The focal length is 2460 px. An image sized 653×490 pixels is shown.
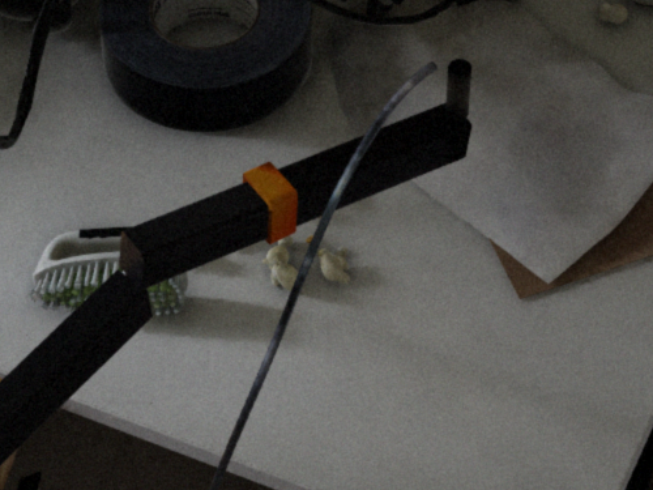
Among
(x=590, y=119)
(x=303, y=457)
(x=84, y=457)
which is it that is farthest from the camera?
(x=84, y=457)

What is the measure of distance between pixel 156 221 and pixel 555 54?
668mm

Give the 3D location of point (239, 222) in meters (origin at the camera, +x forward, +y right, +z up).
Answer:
(1.213, -0.043, 0.011)

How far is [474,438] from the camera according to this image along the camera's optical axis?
160.6 centimetres

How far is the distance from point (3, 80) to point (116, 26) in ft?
0.326

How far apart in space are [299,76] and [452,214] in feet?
0.527

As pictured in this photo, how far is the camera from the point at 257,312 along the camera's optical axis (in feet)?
5.483

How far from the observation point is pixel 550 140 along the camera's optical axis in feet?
5.748

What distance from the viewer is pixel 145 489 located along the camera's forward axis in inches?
97.43

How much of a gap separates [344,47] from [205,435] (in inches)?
13.88

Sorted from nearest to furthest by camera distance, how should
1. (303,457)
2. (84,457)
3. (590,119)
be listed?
(303,457), (590,119), (84,457)

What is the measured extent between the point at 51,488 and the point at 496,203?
897 mm

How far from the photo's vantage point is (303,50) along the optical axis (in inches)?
69.92

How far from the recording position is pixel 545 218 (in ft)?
5.600

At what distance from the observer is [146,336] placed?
5.443 feet

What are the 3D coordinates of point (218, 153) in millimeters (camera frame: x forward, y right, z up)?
(1761, -77, 65)

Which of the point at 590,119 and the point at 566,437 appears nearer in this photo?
the point at 566,437

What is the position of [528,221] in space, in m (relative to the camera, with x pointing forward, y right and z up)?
(1.708, 0.140, 0.016)

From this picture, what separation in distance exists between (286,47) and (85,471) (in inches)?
33.25

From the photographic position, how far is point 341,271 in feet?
5.518

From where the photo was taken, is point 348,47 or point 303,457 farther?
point 348,47

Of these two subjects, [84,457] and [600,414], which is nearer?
[600,414]

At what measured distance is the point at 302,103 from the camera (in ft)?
5.876
